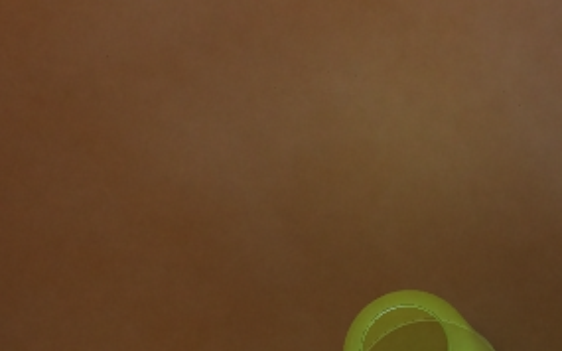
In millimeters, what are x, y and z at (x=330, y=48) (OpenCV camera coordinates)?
(27, -69, 824)

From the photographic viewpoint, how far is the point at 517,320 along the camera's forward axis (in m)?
0.744

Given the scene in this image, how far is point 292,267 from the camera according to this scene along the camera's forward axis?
78.0 centimetres

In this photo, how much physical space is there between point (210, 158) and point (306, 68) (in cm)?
7.2

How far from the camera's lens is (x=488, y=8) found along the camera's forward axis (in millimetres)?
813

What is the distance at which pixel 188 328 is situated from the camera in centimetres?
77.9

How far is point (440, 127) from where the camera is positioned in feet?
2.600

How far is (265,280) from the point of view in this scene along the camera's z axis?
0.780m

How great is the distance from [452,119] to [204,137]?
0.134m

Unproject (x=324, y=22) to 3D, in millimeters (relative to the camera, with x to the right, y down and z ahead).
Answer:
(24, -84, 831)

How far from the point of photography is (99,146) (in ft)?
2.724

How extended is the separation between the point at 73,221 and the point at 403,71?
0.630ft

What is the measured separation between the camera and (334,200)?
0.789 meters

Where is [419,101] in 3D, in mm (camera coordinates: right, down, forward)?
(73, -39, 801)

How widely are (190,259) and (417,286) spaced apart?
0.120m

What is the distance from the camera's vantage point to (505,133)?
783 mm
